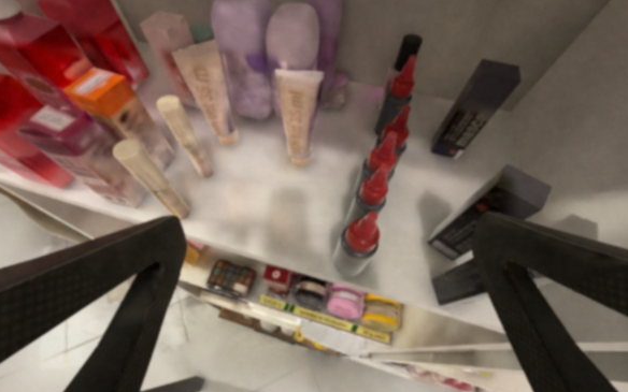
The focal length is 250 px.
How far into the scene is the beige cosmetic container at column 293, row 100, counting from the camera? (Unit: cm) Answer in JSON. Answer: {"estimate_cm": 22.6}
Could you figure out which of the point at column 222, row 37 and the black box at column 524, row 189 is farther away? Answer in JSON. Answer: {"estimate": "point at column 222, row 37"}
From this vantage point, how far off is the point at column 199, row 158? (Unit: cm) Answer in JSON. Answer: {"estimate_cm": 26.1}
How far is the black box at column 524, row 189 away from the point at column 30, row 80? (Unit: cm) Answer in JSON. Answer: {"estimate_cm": 46.2}
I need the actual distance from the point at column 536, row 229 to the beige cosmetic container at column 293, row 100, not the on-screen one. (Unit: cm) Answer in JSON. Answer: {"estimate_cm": 20.1}
